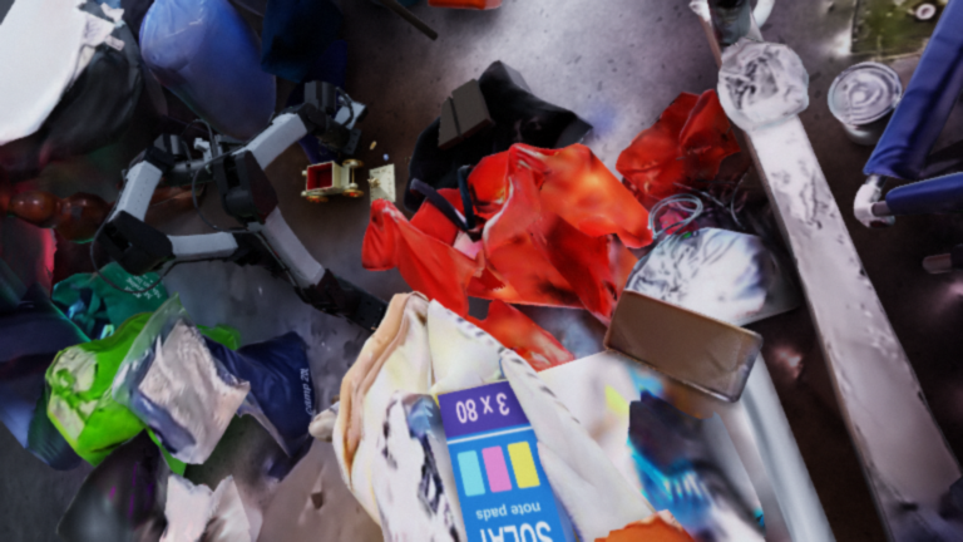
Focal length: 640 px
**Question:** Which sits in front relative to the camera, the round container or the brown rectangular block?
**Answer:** the brown rectangular block

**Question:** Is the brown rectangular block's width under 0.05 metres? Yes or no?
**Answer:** no

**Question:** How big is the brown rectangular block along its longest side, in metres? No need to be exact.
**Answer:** 0.16 metres

